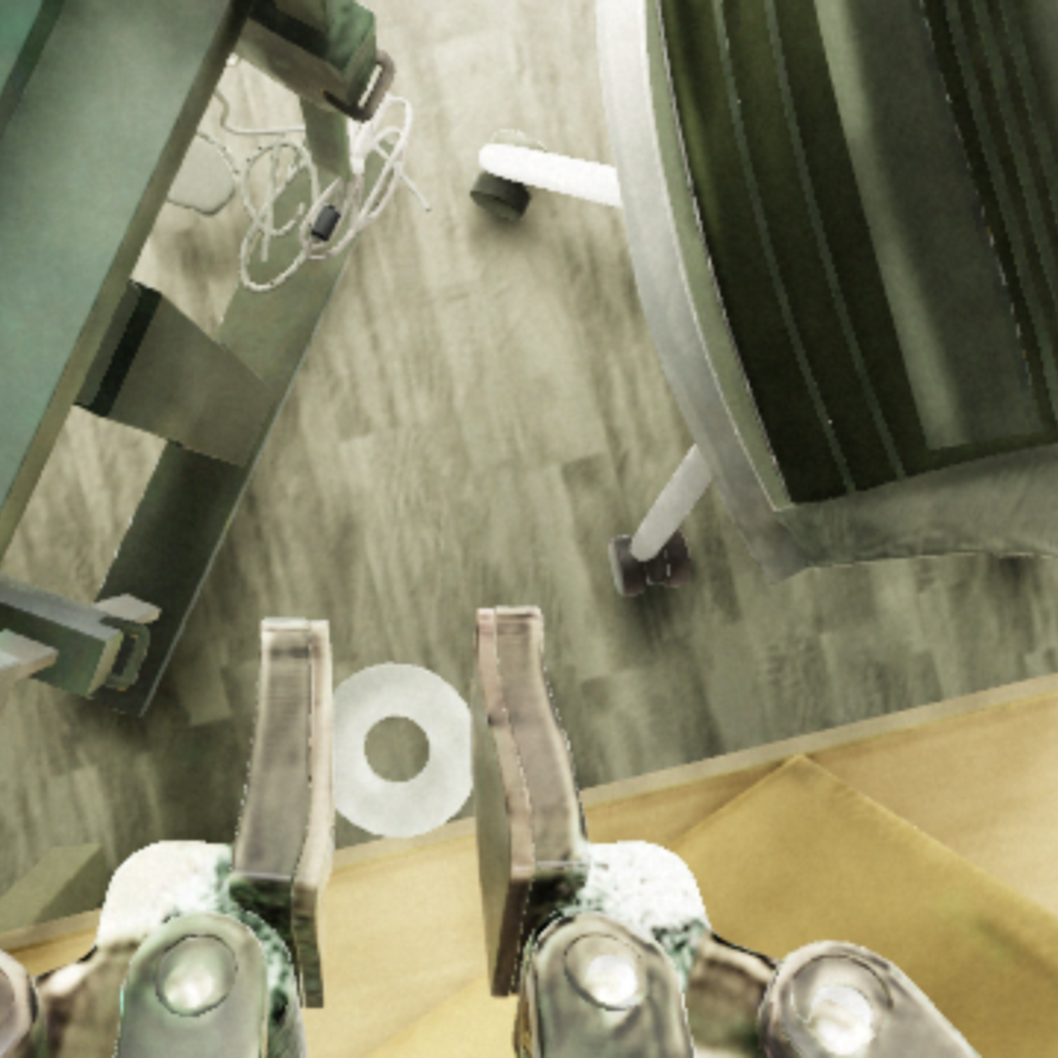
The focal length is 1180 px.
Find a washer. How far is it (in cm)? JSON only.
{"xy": [389, 683], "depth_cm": 14.4}
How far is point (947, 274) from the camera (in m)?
0.51
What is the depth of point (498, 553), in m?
1.20
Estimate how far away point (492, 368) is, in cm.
119.5
